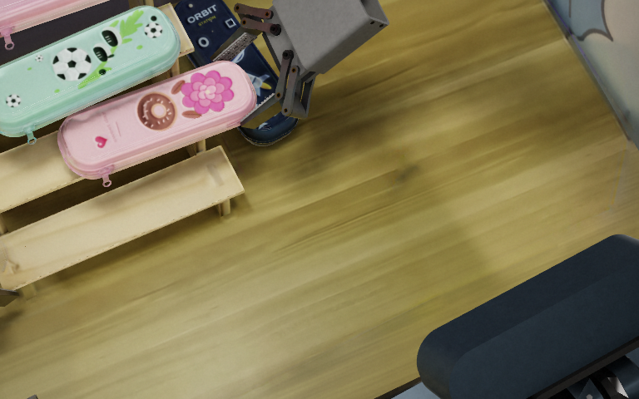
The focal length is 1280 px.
the pink pencil case at pixel [189, 102] range from camera = 1.39 metres.
camera range to the spot at pixel [289, 46] = 1.37 metres.
the wooden tiered rack at pixel [76, 228] depth (from camera) = 1.44 metres.
the spot at pixel [17, 232] depth estimate = 1.43 metres.
depth reading for the mint green pencil case at pixel [114, 58] = 1.34 metres.
point-to-point distance the wooden tiered rack at pixel [76, 228]–the pink pencil case at pixel [189, 102] = 0.20 metres.
camera range to the spot at pixel [201, 199] = 1.46 metres.
